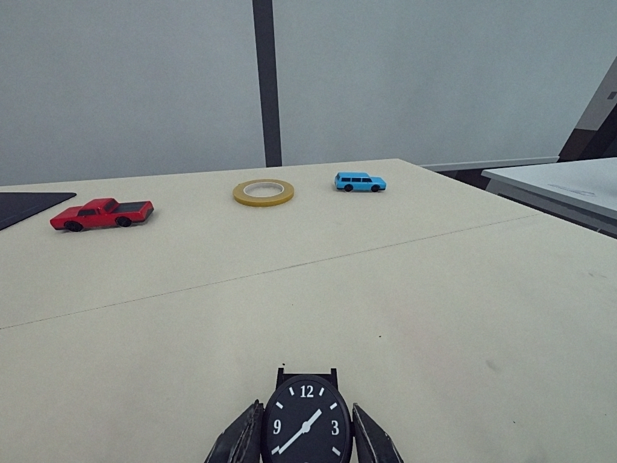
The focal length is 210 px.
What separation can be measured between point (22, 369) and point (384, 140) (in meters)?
0.931

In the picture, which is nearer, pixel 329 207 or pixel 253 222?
pixel 253 222

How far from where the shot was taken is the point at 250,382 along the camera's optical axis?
0.144 m

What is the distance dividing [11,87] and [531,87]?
1.601m

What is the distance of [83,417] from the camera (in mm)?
126

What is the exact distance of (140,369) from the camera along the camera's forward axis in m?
0.149

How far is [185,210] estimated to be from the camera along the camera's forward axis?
0.348m

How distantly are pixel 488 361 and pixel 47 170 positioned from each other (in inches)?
34.33

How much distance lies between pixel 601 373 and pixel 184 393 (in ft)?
0.980

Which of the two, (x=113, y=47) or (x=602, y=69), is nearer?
(x=113, y=47)

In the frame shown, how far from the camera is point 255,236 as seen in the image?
291 millimetres

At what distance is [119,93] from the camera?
47.7cm

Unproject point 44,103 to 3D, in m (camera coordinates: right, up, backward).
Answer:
(-0.565, 0.272, -0.446)

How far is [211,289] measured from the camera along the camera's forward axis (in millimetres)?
211

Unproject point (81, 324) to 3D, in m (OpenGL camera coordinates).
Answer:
(-0.192, -0.078, -0.176)

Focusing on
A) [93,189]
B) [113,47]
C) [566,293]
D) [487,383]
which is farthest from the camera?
[113,47]

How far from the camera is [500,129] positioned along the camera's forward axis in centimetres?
92.4
